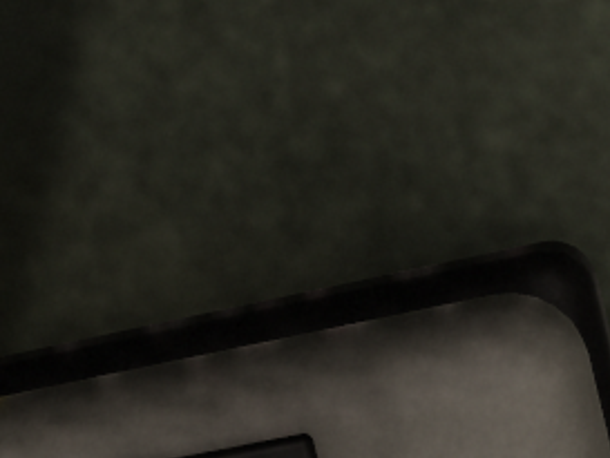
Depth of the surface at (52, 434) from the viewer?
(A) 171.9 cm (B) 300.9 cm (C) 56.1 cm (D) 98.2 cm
D
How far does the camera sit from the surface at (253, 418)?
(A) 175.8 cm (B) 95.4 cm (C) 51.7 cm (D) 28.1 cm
B
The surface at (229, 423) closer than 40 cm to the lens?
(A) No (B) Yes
A
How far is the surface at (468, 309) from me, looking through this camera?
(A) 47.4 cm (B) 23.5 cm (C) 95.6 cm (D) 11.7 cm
C
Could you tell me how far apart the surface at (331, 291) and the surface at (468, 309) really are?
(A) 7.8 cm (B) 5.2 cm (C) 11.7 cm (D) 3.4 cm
C
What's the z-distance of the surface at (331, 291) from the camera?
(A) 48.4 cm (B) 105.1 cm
B
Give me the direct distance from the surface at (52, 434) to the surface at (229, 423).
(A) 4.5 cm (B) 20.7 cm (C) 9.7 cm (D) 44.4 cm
C
